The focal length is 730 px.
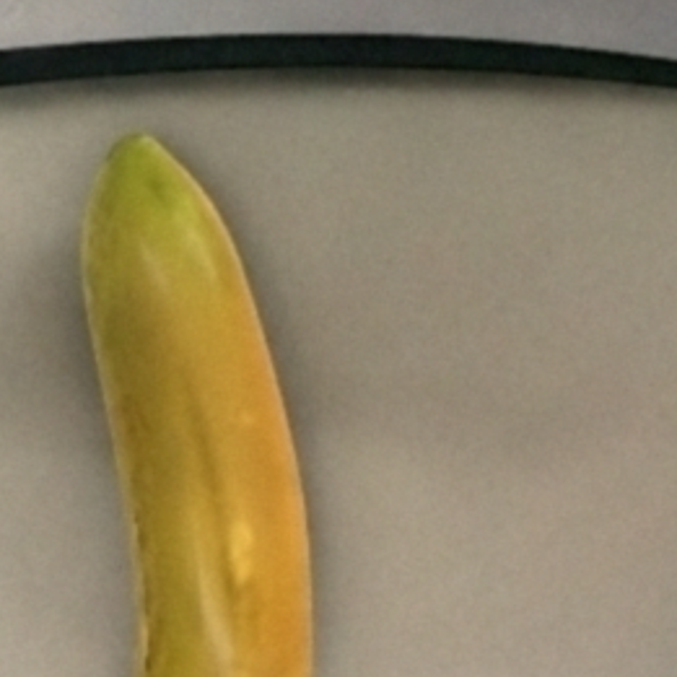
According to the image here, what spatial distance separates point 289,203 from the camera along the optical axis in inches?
6.97

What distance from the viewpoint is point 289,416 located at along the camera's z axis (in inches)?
6.85

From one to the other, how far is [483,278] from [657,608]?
10.7 centimetres

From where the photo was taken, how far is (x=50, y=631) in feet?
0.53

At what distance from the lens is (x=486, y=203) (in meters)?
0.18

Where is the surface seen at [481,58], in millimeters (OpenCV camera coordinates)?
(39, -74, 183)

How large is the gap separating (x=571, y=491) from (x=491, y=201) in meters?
0.08

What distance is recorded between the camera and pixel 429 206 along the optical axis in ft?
0.60

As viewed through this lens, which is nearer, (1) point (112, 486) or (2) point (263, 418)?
(2) point (263, 418)

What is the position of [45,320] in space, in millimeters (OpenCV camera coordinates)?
(-70, -5, 166)

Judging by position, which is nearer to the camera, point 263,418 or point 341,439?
point 263,418

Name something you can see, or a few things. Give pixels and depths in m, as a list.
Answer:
- yellow banana [211, 543]: 0.134 m

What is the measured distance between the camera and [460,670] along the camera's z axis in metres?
0.18

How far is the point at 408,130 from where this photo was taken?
18.3cm

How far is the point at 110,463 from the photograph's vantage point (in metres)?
0.17

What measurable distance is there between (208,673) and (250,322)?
2.80 inches

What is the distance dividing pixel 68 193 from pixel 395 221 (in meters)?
0.08
